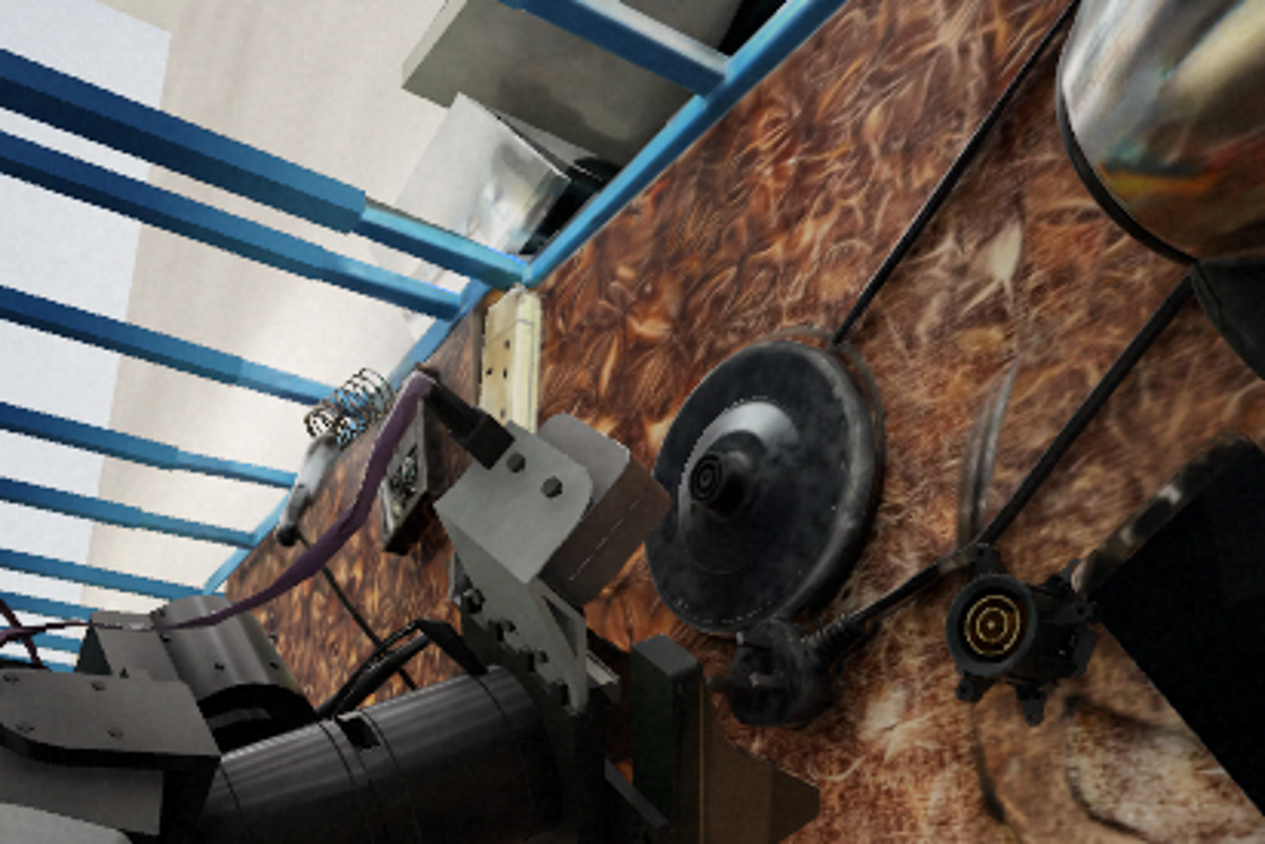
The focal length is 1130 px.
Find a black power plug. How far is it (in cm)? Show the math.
Location: (781, 670)
Opposite edges: (783, 617), (791, 726)
Apparent size = √((791 - 783)² + (726 - 617)²) = 109 px
Physical size ≈ 4.8 cm
Distance = focal length × physical size / apparent size = 1130 × 4.8 / 109 = 49.8 cm
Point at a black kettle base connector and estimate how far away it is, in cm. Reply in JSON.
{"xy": [987, 615], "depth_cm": 40.4}
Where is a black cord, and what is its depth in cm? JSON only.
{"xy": [870, 612], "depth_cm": 46.3}
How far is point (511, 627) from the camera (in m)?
0.341
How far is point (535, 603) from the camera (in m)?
0.298
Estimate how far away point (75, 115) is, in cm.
66.2
